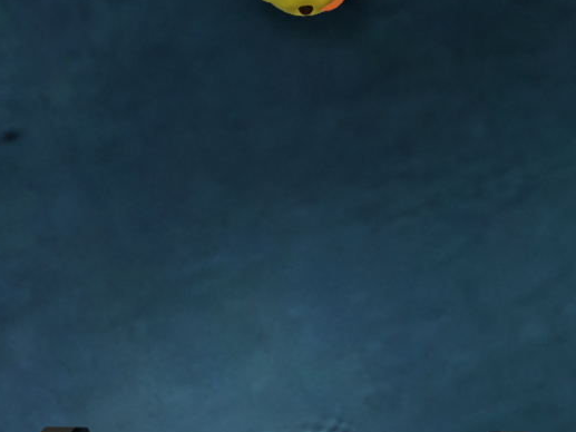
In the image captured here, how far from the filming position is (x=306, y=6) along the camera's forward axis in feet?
0.849

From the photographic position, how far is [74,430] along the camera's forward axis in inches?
5.63

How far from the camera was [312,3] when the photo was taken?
0.848 ft

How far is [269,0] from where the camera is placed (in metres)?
0.264

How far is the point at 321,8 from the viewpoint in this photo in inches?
10.33

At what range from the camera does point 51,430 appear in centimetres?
14.3

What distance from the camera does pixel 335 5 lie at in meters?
0.262

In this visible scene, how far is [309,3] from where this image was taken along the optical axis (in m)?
0.258

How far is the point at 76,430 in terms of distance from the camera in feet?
0.469
